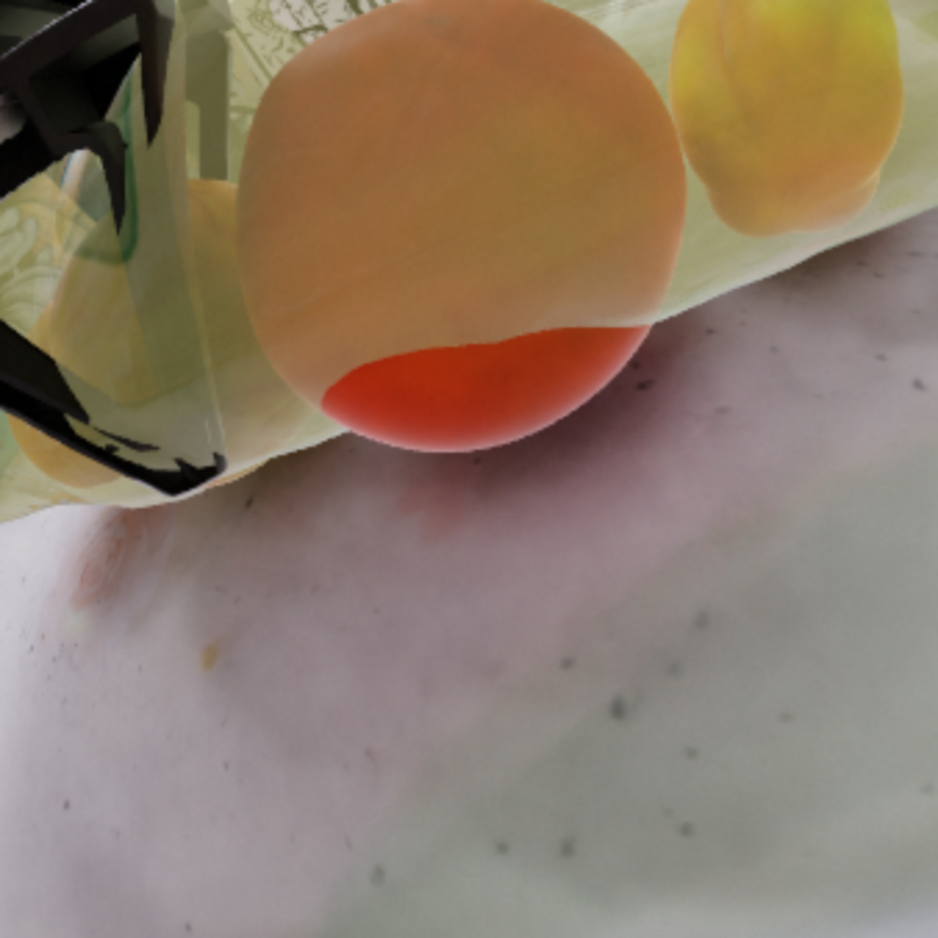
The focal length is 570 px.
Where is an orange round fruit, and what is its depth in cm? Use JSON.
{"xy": [492, 389], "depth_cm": 6.7}
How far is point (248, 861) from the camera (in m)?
0.061
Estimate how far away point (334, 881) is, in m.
0.056
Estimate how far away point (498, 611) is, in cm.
7.7
